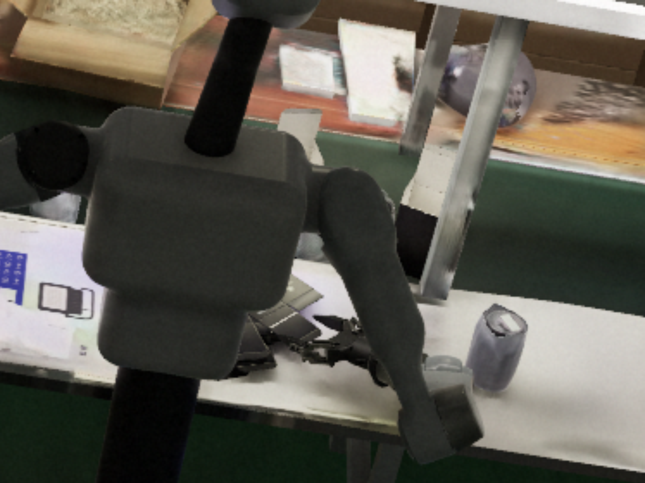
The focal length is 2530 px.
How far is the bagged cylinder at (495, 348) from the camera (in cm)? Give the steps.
True size ≈ 14.0 cm
Endpoints: (485, 389), (507, 308)
Apparent size = √((507 - 485)² + (389 - 308)²) = 84 px
Distance from the camera = focal length × true size / apparent size = 2530 × 14.0 / 84 = 421.7 cm
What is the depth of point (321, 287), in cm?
438.8
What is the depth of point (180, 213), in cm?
358.9
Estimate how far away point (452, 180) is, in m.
4.29
